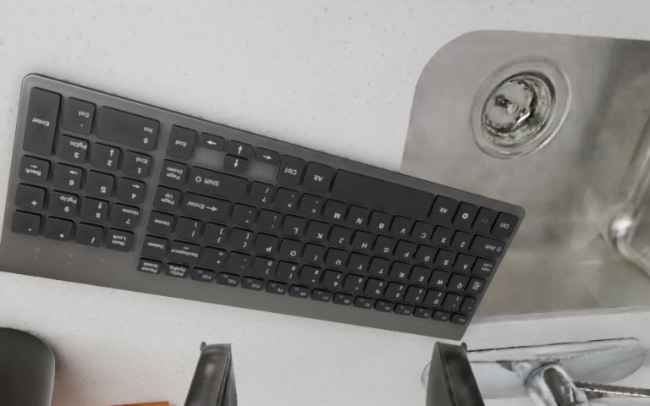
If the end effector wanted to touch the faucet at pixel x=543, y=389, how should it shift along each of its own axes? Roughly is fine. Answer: right 0.21 m; down 0.29 m; forward 0.24 m
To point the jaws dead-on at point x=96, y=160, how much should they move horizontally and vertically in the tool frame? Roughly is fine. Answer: left 0.14 m; down 0.03 m
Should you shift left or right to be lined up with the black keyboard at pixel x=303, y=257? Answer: left
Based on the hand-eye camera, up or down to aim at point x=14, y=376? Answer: down
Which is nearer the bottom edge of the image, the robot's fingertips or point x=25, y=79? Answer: the robot's fingertips
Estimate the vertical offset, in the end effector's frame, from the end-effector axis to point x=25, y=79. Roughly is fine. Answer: up 0.02 m
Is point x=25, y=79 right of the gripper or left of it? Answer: left
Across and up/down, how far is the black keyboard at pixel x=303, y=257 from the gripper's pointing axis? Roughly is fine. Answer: left 0.02 m; down 0.12 m
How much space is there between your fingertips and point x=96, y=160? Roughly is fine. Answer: roughly 0.24 m
